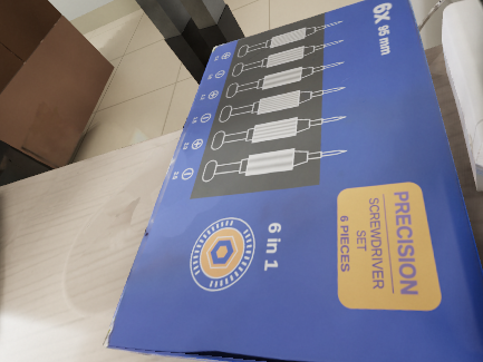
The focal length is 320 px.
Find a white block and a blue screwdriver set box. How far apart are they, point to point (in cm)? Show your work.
White block: pixel (460, 26), depth ≈ 15.1 cm
Blue screwdriver set box: pixel (290, 228), depth ≈ 14.1 cm
Gap in the image plane ≈ 12.1 cm
Depth gap = 15.1 - 14.1 = 1.0 cm
Total distance = sqrt(gap in the image plane^2 + depth gap^2) = sqrt(12.1^2 + 1.0^2) = 12.1 cm
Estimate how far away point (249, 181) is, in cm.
16.6
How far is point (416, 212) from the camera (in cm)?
12.5
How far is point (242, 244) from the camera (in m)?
0.145
